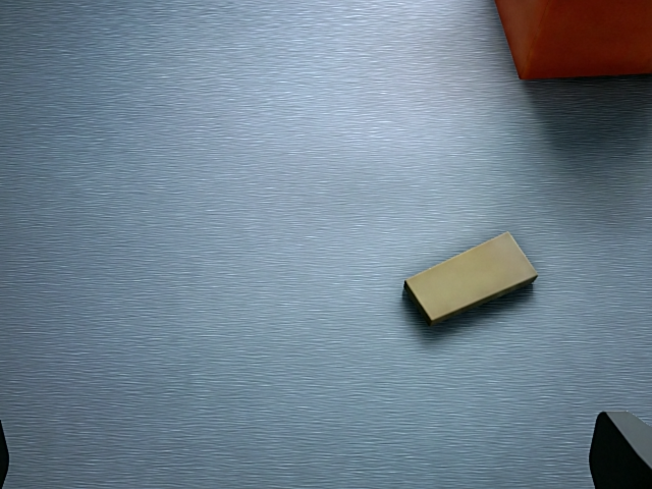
> Which has the larger depth value, point x=131, y=483 or point x=199, y=76?
Point x=199, y=76 is further away.
> Tell me how far into the scene the small tan rectangular block near x=446, y=296 sits, measured from the camera.
Maybe 39.3 centimetres.
> Taking depth into account, what's the distance between point x=193, y=479 and the small tan rectangular block near x=446, y=296?
Around 16.5 centimetres, point to point.
> how far apart point x=91, y=52 and point x=131, y=483
Just about 28.2 centimetres.
> In terms of distance from the camera, does point x=193, y=479 exceed point x=91, y=52? (Y/N)
N
> what is distance of point x=565, y=143 to the camera
Approximately 44.6 centimetres.
> Between point x=199, y=76 and point x=565, y=143, how far is it?
Looks like 23.9 centimetres.
